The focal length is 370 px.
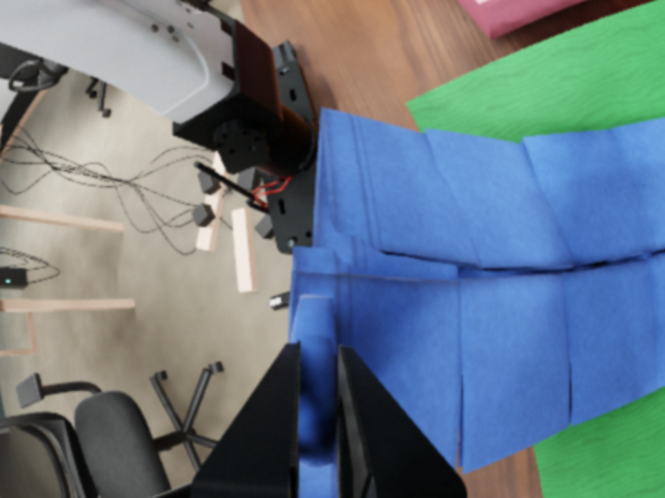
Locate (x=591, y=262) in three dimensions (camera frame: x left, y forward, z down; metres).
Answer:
(-0.147, 0.175, 0.007)

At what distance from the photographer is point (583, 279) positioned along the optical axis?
16.9 centimetres

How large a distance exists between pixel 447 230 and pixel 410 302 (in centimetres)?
4.4

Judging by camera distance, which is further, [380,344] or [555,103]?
[555,103]

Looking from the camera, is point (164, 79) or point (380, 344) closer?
point (380, 344)

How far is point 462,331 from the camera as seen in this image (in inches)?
5.62

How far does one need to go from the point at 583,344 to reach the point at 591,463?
106mm

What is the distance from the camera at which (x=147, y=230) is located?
1578 millimetres

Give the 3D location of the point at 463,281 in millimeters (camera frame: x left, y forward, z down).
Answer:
(-54, 147, 13)

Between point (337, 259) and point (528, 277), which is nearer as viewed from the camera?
point (337, 259)

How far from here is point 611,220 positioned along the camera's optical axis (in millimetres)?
178

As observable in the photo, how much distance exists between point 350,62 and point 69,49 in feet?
0.975

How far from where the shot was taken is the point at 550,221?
182mm

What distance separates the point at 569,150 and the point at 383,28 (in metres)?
0.258

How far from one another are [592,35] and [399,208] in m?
0.228

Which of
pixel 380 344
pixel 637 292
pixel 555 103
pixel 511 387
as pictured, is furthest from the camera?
pixel 555 103

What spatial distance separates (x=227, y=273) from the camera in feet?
4.416

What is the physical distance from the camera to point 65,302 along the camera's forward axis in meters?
1.242

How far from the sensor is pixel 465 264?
0.153m

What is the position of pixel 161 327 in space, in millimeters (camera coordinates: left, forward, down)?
(751, 1487, 345)

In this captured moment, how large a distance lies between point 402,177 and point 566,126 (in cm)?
14.6

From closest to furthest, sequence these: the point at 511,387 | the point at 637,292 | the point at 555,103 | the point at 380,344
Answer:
the point at 380,344
the point at 511,387
the point at 637,292
the point at 555,103

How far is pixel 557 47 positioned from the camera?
21.3cm
